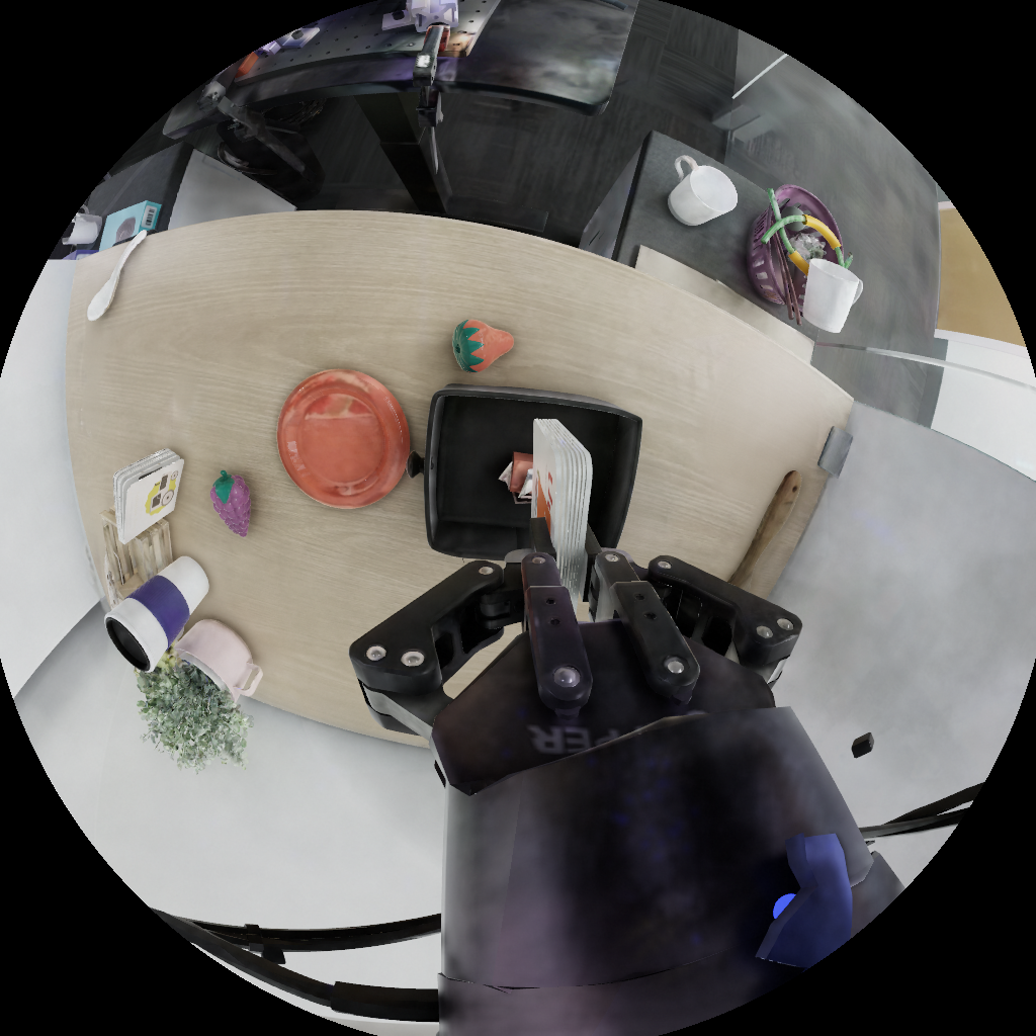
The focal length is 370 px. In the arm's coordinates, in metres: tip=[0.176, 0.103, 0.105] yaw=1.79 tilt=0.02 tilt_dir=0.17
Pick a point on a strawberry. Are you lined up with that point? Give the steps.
Strawberry: pixel (472, 343)
Spot straight below the gripper: (541, 486)
Gap right in the image ~ -0.046 m
Gap up in the image ~ 0.092 m
Image right, in the arm's axes = (cos(yaw), sin(yaw)) = (cos(1.79), sin(1.79)) = (-0.217, 0.976)
Image up, in the arm's axes = (-sin(yaw), cos(yaw)) = (-0.976, -0.217)
Move = gap right * image right + gap up * image up = -0.046 * (-0.217, 0.976) + 0.092 * (-0.976, -0.217) = (-0.080, -0.065) m
Target = tip + move = (0.176, 0.103) + (-0.080, -0.065) = (0.096, 0.038) m
Distance to move = sqrt((-0.080)**2 + (-0.065)**2) = 0.103 m
Lined up (within 0.02 m)? 0.103 >= 0.02, so no
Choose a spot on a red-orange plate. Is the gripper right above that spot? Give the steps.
Red-orange plate: pixel (338, 435)
Spot straight below the gripper: (541, 486)
Gap right in the image ~ -0.183 m
Gap up in the image ~ 0.016 m
Image right, in the arm's axes = (cos(yaw), sin(yaw)) = (cos(1.79), sin(1.79)) = (-0.217, 0.976)
Image up, in the arm's axes = (-sin(yaw), cos(yaw)) = (-0.976, -0.217)
Move = gap right * image right + gap up * image up = -0.183 * (-0.217, 0.976) + 0.016 * (-0.976, -0.217) = (0.024, -0.182) m
Target = tip + move = (0.176, 0.103) + (0.024, -0.182) = (0.200, -0.079) m
Distance to move = sqrt(0.024**2 + (-0.182)**2) = 0.184 m
Lined up (within 0.02 m)? 0.184 >= 0.02, so no
